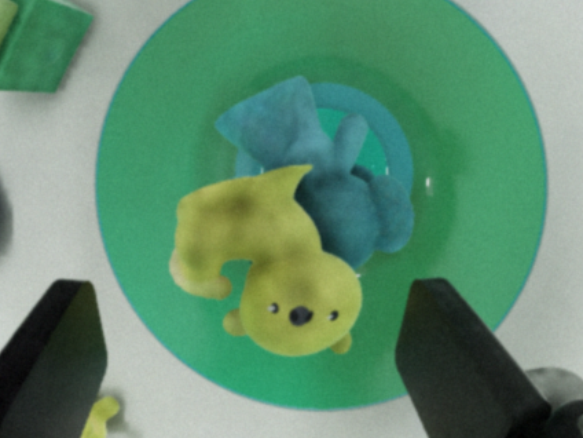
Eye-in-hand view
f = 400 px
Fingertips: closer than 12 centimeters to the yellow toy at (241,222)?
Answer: Yes
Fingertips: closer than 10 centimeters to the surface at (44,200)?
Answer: No
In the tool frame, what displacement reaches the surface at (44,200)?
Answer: Left 13.0 centimeters, down 3.5 centimeters, forward 16.1 centimeters
